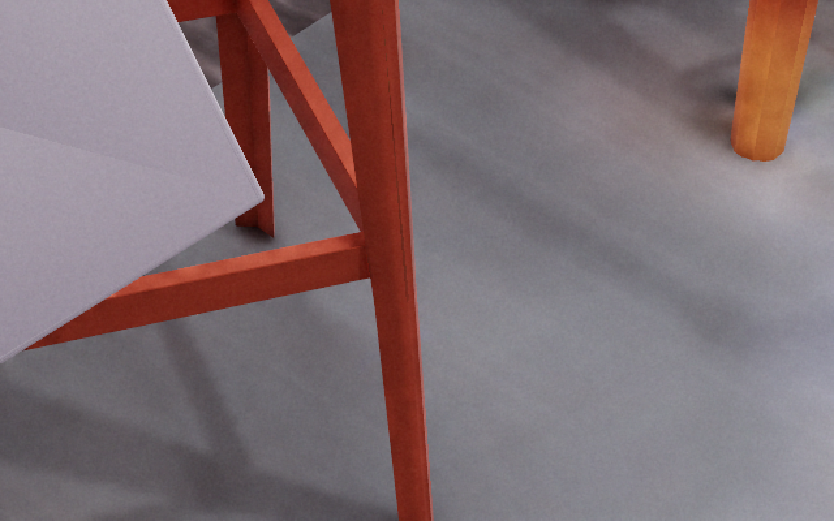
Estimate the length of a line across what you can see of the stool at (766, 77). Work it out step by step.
Real size ~ 4.4 cm
Endpoints: (738, 74), (799, 82)
Size in pixels = sqrt((799 - 738)**2 + (82 - 74)**2) = 62 px
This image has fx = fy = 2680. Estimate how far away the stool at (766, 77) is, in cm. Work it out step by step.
Distance = focal length * real size / size in pixels = 2680 * 4.4 / 62 = 190.2 cm
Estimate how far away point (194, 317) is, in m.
1.787
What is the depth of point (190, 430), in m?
1.704
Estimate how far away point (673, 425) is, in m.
1.733
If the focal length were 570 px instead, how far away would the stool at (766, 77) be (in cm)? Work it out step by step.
Distance = focal length * real size / size in pixels = 570 * 4.4 / 62 = 40.5 cm
